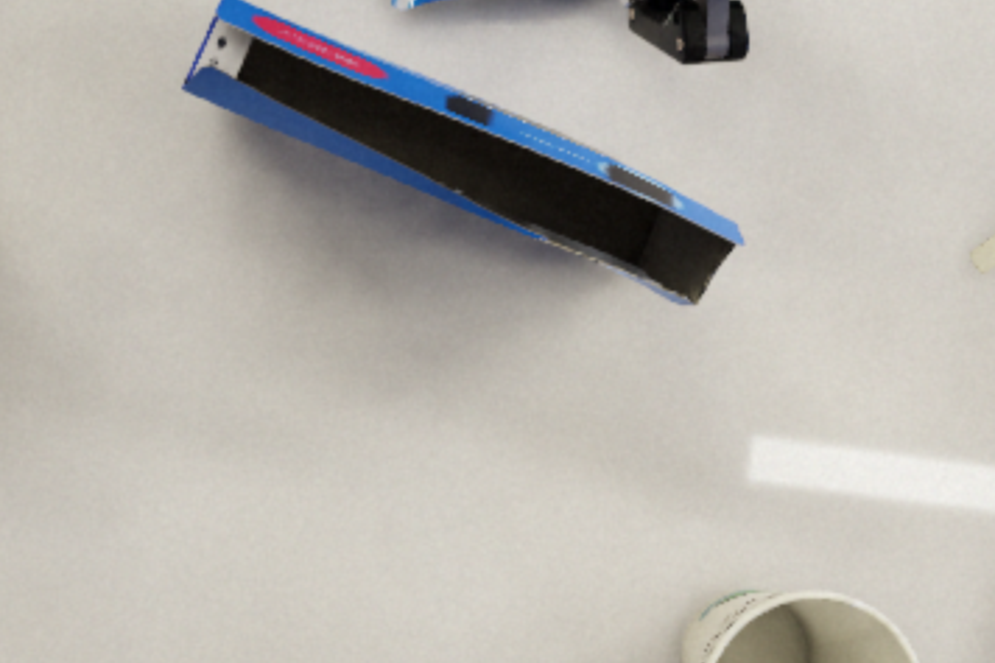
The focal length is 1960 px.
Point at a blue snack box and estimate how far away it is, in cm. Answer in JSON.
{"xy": [465, 172], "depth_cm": 84.2}
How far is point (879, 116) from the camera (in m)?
0.87
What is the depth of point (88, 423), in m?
0.81
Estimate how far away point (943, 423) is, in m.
0.87
